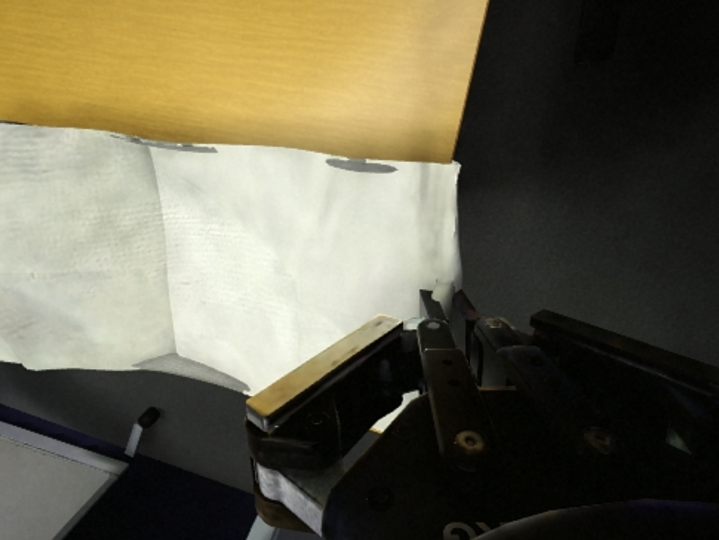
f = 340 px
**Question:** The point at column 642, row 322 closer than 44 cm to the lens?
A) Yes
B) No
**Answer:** B

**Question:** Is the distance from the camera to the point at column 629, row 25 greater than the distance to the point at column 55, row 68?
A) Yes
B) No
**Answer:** A

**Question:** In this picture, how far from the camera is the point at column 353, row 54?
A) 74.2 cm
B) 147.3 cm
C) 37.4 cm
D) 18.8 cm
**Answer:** D

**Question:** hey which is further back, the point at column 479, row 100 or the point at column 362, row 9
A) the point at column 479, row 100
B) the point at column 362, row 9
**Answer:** A

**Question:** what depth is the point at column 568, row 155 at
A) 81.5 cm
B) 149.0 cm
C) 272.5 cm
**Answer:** A

